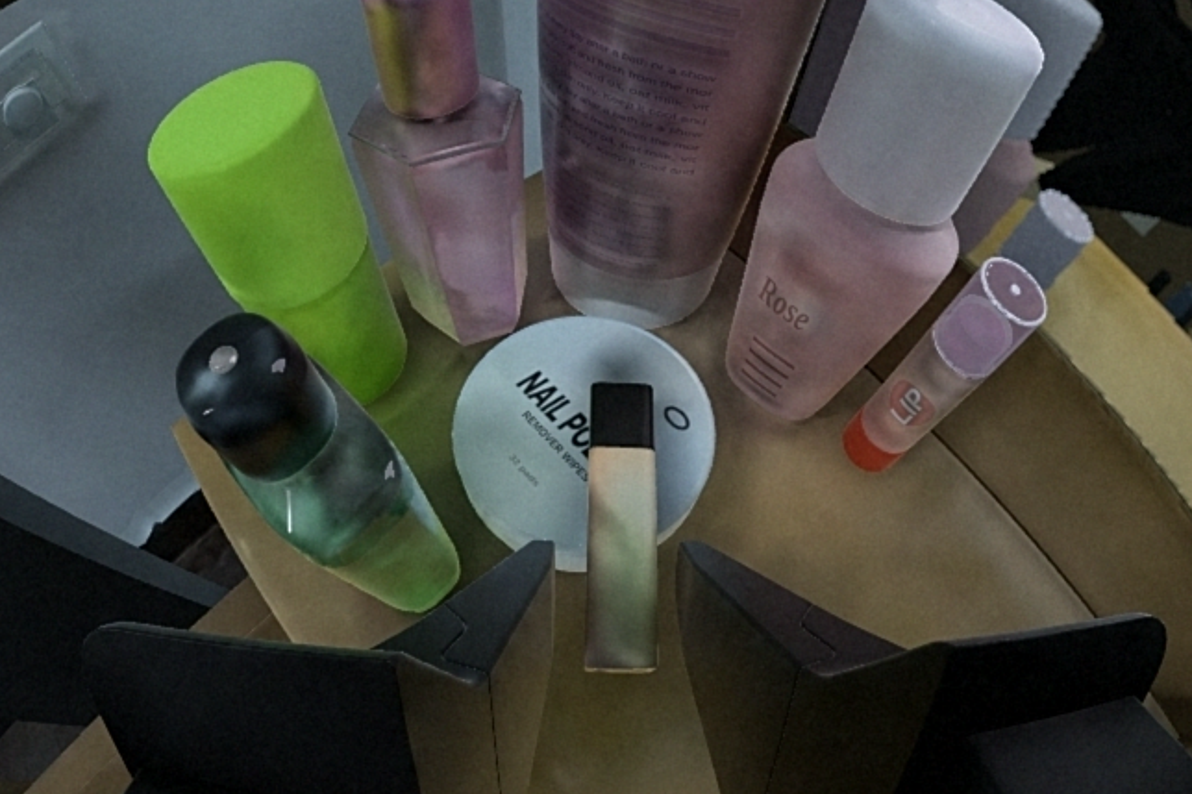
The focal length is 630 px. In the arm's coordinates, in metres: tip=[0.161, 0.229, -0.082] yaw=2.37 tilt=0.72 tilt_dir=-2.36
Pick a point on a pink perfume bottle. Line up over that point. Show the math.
Pink perfume bottle: at (476, 154)
Going straight down, the gripper lands at: (612, 580)
Offset right in the image ≈ -0.027 m
Offset up in the image ≈ 0.070 m
Image right, in the arm's axes = (cos(yaw), sin(yaw)) = (cos(2.37), sin(2.37)) = (-0.717, 0.697)
Image up, in the arm's axes = (-sin(yaw), cos(yaw)) = (-0.697, -0.717)
Move = offset right · image right + offset up · image up = -0.027 · (-0.717, 0.697) + 0.070 · (-0.697, -0.717) = (-0.029, -0.069) m
Goal = tip + move = (0.161, 0.229) + (-0.029, -0.069) = (0.132, 0.160) m
Length of the move = √((-0.029)² + (-0.069)²) = 0.075 m
Lined up already (within 0.02 m)? 0.075 ≥ 0.02, so no
